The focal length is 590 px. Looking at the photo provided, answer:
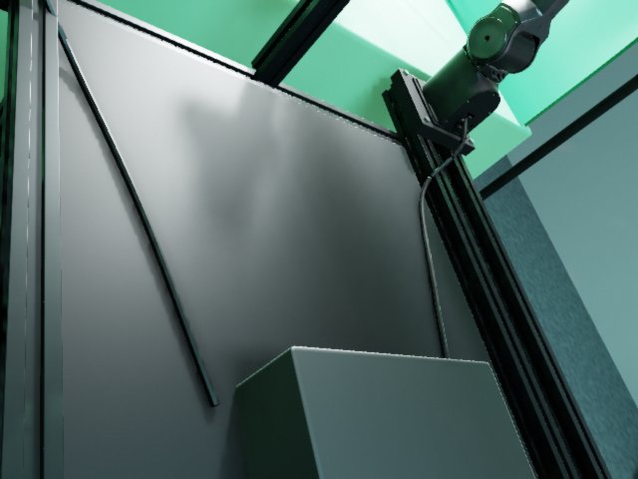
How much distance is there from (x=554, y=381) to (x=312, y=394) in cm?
42.7

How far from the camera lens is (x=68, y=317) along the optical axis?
376mm

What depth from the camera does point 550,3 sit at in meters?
0.746

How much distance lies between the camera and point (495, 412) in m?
0.496

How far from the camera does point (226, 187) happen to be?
1.783 ft

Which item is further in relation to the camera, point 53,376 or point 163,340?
point 163,340

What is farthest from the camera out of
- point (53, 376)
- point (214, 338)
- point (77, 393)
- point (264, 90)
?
point (264, 90)

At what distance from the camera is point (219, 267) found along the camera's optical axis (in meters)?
0.483

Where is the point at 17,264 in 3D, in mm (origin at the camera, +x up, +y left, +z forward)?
(-15, 177, 347)

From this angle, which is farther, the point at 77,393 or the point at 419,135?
the point at 419,135

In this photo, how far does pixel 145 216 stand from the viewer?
0.452 m

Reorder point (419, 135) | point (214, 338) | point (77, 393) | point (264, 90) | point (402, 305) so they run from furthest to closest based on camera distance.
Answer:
point (419, 135) > point (264, 90) > point (402, 305) > point (214, 338) > point (77, 393)

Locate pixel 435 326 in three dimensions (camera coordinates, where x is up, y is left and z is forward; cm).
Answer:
(-9.4, -12.5, 63.8)

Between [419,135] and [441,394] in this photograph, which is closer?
[441,394]

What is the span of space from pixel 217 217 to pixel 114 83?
0.493 ft

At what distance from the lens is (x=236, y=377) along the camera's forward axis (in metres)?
0.434

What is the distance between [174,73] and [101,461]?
1.254 ft

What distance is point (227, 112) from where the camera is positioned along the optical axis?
609 millimetres

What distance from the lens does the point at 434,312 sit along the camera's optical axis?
65.1cm

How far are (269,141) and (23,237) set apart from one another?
0.315 m

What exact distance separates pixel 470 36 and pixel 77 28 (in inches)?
19.50

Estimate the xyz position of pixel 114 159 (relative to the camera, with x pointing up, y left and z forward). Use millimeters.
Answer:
(64, 164, 474)

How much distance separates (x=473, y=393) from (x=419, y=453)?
3.99 inches
